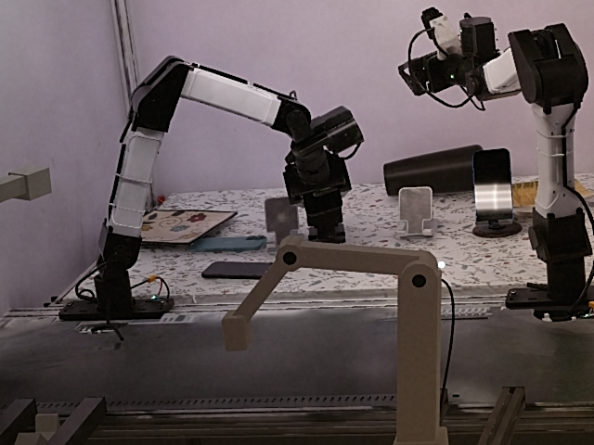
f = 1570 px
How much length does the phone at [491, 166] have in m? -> 0.15 metres.
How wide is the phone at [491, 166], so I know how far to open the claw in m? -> 0.07 metres.
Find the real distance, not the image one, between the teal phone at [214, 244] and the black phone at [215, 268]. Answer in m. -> 0.17 metres.
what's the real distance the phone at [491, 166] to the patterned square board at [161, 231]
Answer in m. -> 0.71 metres.
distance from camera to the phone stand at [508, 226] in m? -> 3.02 metres.
